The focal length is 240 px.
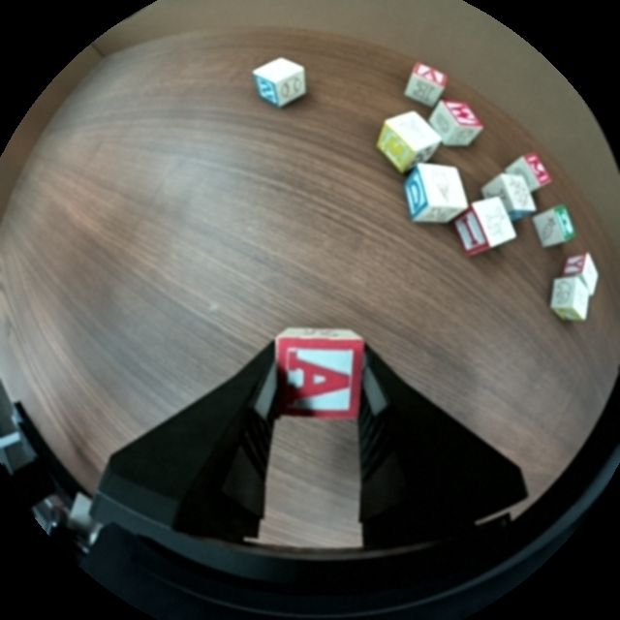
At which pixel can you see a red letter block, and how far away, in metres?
[454, 116], 0.117 metres

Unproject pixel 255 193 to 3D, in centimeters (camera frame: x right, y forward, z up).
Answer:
(-3.9, 15.3, 8.3)

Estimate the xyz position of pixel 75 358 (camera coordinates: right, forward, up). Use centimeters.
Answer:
(-24.8, 16.0, -5.2)

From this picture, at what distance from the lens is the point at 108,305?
0.517ft

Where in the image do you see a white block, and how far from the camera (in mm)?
[442, 192], 118 mm

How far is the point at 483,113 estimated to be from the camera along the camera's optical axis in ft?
0.477

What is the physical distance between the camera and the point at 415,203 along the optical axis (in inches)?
5.41

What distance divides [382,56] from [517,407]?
39.1 centimetres

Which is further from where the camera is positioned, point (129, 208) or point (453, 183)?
point (129, 208)

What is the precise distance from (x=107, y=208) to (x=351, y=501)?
0.348m

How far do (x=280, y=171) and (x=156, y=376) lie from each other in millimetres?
182

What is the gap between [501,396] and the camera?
14.6cm

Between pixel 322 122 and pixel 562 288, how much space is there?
0.259m

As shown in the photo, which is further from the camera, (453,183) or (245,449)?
(453,183)

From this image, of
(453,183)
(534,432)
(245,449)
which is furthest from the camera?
(534,432)

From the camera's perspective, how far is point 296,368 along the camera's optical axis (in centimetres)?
8.0

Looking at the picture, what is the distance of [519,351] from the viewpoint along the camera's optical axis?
0.477ft

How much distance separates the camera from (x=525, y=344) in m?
0.145

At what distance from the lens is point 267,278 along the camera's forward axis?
0.153 meters
